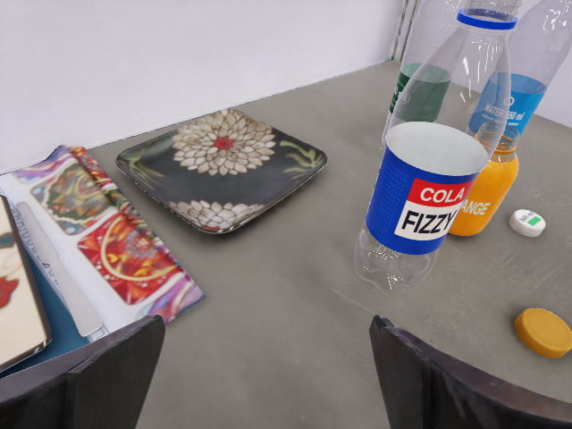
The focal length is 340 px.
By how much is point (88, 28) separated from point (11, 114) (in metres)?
0.142

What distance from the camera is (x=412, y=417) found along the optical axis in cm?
10.1

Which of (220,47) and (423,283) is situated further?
(220,47)

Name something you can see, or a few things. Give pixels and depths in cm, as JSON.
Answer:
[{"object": "orange bottle cap", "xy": [546, 332], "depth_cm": 28.0}, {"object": "clear bottle", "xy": [445, 102], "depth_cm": 18.9}, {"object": "black square floral tableware", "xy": [188, 173], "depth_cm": 42.1}, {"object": "silver knife", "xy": [74, 300], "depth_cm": 28.8}]

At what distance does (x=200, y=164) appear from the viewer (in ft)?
1.431

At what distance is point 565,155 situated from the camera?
1.661ft

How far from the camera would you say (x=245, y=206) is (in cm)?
37.1

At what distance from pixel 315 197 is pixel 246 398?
0.233 m

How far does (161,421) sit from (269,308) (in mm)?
112

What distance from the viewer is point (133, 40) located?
461 millimetres

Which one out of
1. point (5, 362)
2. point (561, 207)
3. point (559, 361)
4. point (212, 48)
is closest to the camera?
point (5, 362)

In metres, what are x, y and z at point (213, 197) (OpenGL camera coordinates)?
(-0.083, 0.019, -0.391)

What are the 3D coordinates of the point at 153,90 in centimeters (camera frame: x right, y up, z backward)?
(-19.9, 18.6, -51.5)

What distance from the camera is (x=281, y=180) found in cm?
41.0

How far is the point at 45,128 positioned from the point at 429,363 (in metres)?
0.530

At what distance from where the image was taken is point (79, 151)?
1.441ft

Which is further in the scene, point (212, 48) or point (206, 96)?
point (206, 96)

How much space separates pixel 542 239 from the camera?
0.375 m
